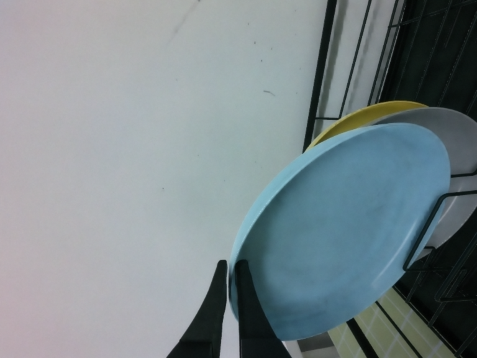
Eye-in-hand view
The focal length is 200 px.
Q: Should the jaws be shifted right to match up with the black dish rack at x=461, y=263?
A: Yes
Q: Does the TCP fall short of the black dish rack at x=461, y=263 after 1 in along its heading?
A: No
